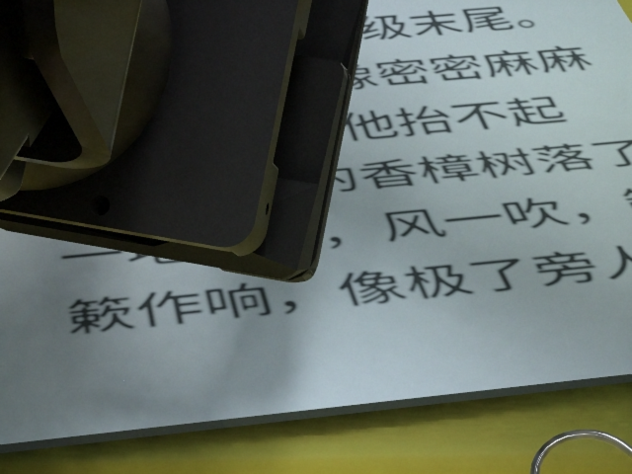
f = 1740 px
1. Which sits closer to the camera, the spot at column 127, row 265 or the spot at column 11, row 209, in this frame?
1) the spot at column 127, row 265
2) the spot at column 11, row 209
2)
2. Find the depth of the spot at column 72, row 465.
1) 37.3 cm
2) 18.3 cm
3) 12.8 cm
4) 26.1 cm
1)
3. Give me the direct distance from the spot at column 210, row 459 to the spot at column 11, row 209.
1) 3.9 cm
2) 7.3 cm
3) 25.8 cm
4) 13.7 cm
2)
